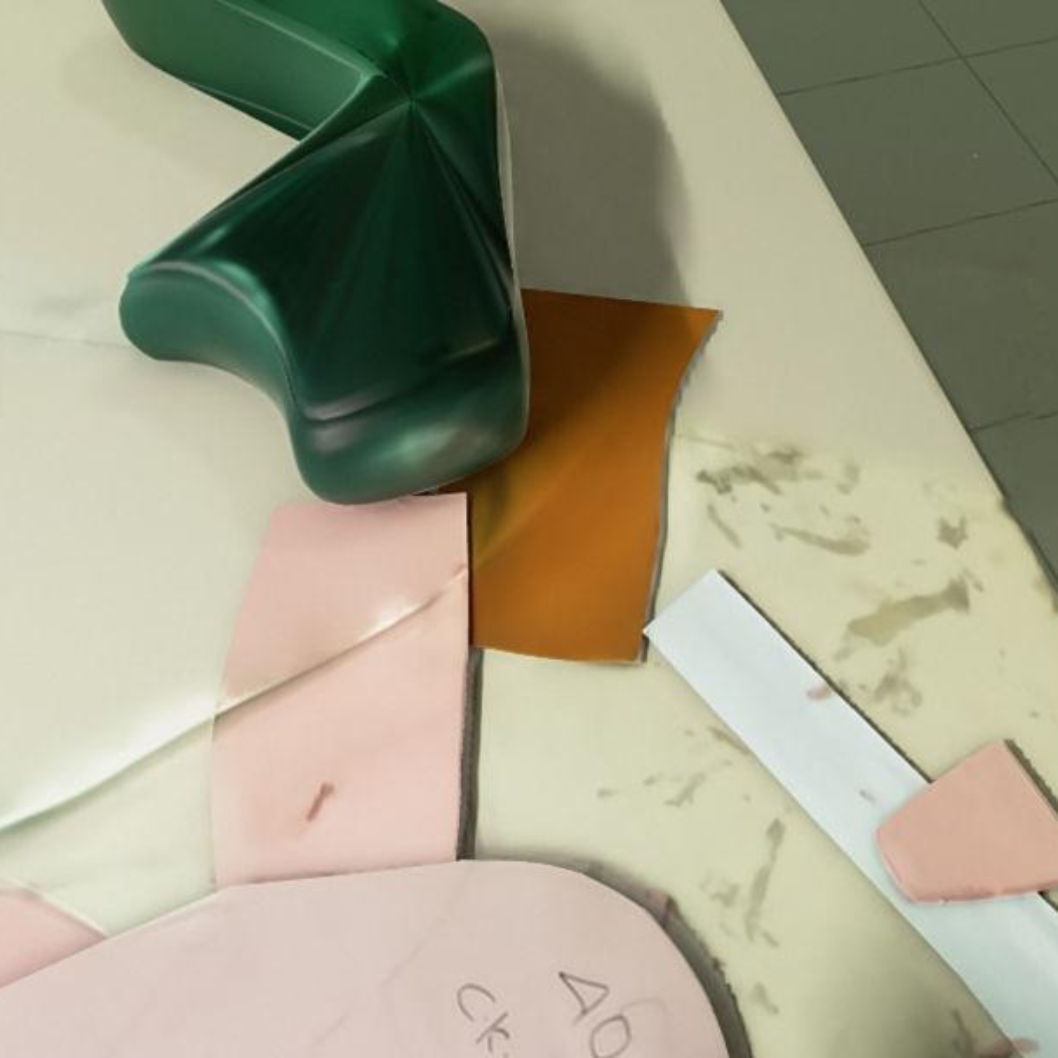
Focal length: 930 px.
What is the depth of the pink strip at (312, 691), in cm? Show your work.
Actual span ≈ 8.2 cm
Edges: (219, 691), (465, 691)
Span in pixels = 465 - 219 = 246 px
Depth = focal length * actual span / span in pixels = 930 * 8.2 / 246 = 31.0 cm
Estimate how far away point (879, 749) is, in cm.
30.3
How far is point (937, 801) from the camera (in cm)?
29.4
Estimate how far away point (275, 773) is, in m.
0.29
